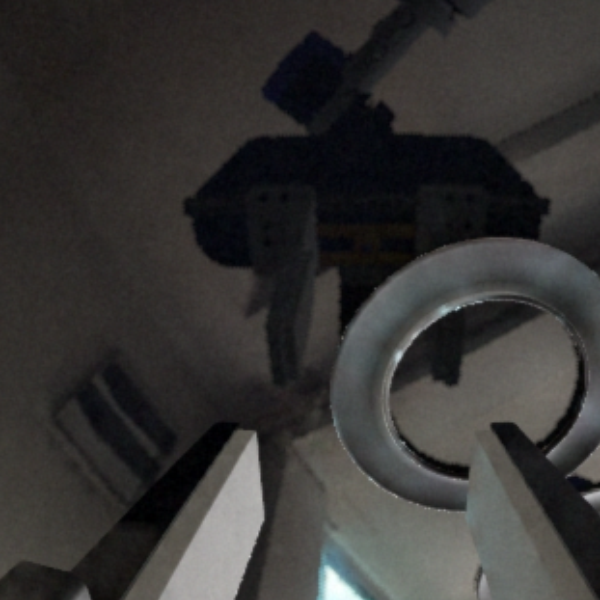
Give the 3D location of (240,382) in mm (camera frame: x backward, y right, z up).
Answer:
(-102, -13, -17)

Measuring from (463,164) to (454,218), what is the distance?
1.0 centimetres

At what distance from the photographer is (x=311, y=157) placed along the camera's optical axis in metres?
0.085

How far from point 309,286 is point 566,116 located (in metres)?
0.059

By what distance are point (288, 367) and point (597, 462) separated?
0.256ft

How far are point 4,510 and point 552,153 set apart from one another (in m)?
0.181

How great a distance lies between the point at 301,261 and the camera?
0.092 metres

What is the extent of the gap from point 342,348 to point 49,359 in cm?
7.1

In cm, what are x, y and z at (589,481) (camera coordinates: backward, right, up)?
(-9.9, 7.1, -4.5)

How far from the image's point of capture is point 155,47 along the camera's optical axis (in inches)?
3.24

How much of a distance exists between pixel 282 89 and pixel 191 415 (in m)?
0.071

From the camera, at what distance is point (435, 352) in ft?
0.308

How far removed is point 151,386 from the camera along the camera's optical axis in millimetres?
105

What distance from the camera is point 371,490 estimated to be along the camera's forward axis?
0.351ft

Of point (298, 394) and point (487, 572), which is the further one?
point (298, 394)

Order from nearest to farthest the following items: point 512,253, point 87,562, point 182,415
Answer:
point 87,562, point 512,253, point 182,415

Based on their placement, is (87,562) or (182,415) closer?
(87,562)

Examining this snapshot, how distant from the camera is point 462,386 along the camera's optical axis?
0.096 meters

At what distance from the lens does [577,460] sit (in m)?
0.096

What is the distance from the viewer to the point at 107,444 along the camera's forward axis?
113 millimetres

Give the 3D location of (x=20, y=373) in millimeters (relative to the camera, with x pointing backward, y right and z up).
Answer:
(-110, -72, -18)

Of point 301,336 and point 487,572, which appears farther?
point 301,336

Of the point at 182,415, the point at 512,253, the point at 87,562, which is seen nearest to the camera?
the point at 87,562
